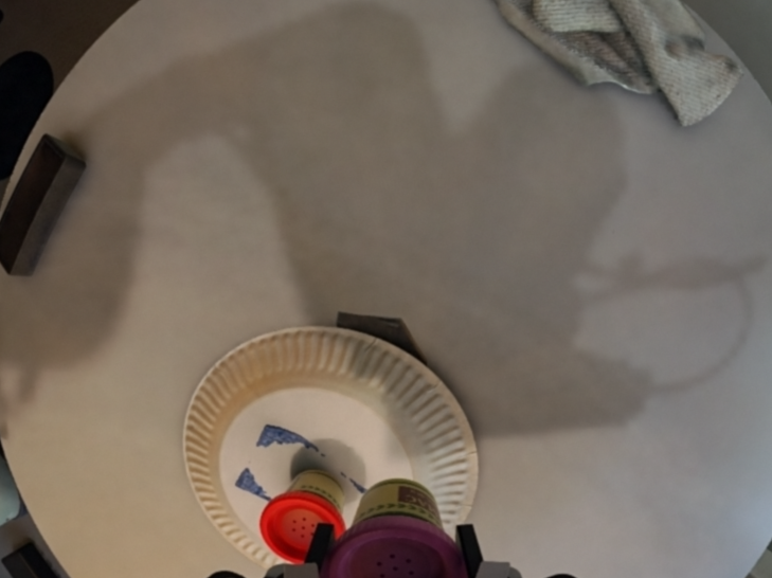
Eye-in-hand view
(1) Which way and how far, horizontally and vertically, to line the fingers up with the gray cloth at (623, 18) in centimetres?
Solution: right: 17 / up: 31
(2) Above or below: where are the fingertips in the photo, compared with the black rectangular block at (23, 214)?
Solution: below
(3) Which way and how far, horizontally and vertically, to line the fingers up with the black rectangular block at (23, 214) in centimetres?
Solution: left: 33 / up: 16
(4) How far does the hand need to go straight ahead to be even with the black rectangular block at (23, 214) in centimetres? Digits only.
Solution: 10
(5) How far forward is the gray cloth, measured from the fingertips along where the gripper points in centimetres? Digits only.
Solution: 9
